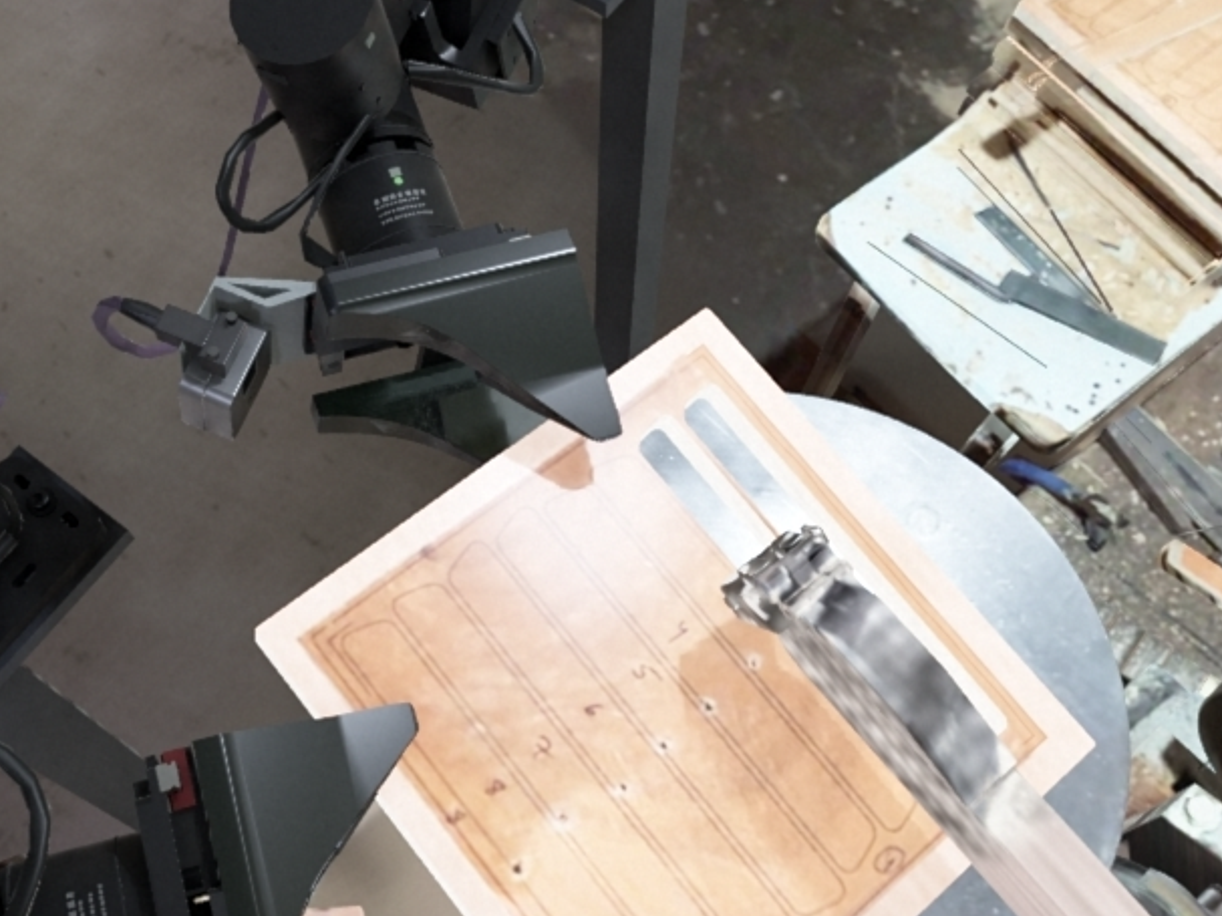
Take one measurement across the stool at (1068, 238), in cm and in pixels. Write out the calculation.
True span: about 22.4 cm
Edges: (1000, 153), (1169, 364)
Apparent span = sqrt((1169 - 1000)^2 + (364 - 153)^2) = 270 px
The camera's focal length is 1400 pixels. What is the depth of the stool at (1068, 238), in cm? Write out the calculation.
Depth = focal length * true span / apparent span = 1400 * 22.4 / 270 = 116.1 cm
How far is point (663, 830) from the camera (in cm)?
52.0
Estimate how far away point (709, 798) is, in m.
0.526
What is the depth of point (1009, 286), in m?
1.136
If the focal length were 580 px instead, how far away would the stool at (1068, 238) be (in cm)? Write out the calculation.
Depth = focal length * true span / apparent span = 580 * 22.4 / 270 = 48.1 cm
